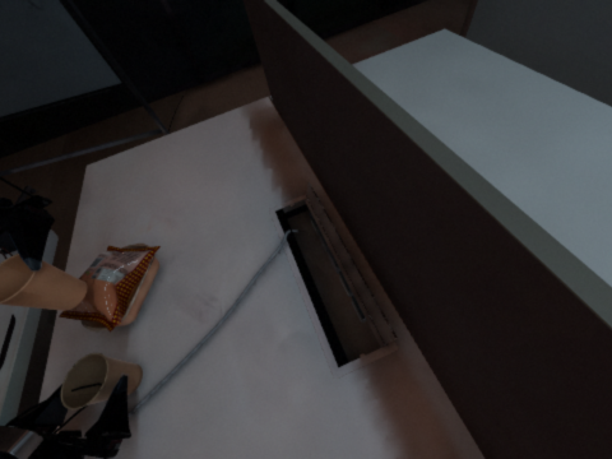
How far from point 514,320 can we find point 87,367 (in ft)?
1.961

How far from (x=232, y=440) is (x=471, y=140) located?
830mm

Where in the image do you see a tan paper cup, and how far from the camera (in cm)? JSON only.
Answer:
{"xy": [111, 374], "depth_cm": 38.3}

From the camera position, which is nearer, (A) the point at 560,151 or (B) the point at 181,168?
(A) the point at 560,151

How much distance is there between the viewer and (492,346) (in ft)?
0.665

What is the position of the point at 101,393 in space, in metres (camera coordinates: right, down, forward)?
(-0.322, 0.256, 0.368)

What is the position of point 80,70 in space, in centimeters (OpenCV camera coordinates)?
(-120.3, -84.5, 124.9)

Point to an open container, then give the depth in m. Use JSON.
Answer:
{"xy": [140, 296], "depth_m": 0.513}

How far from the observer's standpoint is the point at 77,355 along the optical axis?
492mm

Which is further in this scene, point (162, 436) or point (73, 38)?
point (73, 38)

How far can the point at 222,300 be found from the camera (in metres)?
0.509

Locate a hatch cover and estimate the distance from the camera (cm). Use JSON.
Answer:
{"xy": [376, 325], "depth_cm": 42.6}

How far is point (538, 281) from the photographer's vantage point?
0.137 meters

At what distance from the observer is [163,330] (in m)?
0.492

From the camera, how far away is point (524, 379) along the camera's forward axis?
182mm

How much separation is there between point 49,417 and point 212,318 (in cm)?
26.5

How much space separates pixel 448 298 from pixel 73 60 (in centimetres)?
190.4

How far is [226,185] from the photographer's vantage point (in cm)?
68.7

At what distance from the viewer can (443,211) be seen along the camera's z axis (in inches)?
7.53

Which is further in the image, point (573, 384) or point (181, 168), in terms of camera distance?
point (181, 168)
